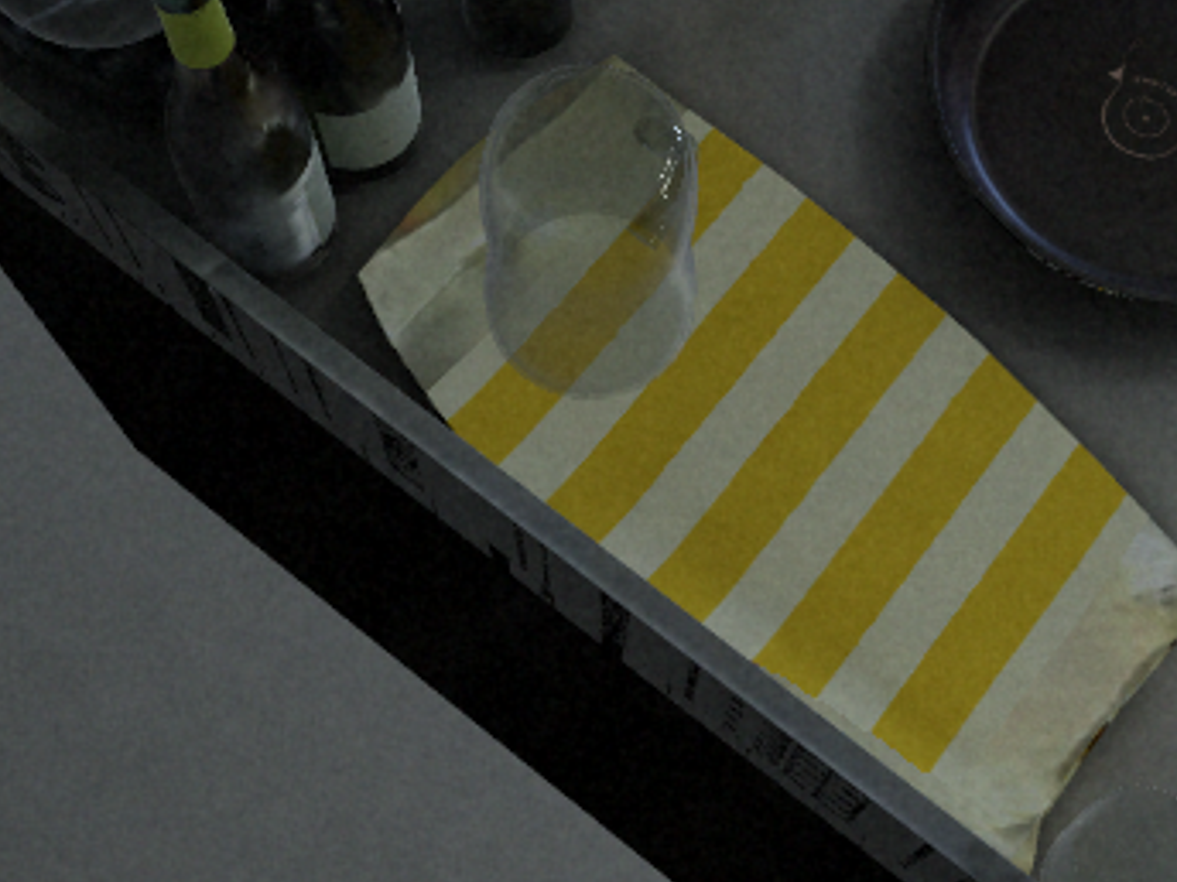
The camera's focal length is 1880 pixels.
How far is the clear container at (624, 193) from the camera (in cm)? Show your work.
Actual span: about 10.9 cm
Edge pixels: (486, 232), (693, 232)
Span in pixels = 693 - 486 = 207 px
Distance = focal length * actual span / span in pixels = 1880 * 10.9 / 207 = 99.0 cm
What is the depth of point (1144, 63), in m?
1.262
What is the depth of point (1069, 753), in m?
1.072
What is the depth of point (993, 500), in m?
1.130
